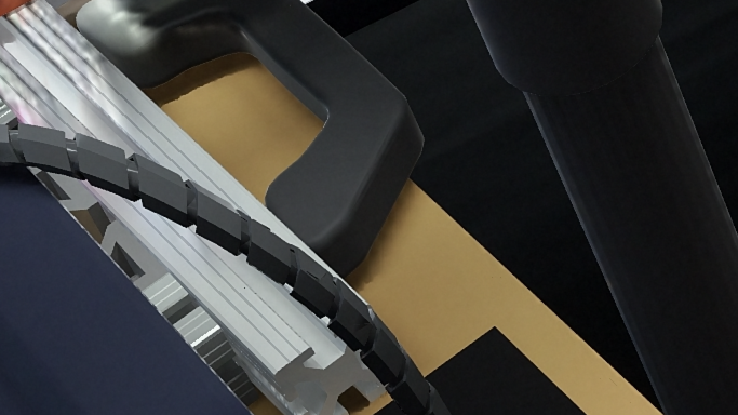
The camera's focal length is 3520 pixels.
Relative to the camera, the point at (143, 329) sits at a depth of 901 millimetres.
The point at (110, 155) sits 941 millimetres from the camera.
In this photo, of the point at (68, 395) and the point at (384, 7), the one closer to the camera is the point at (68, 395).
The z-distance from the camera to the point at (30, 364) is 910 millimetres.
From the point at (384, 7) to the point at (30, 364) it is 568 millimetres.
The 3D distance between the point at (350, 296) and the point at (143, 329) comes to 84 millimetres.
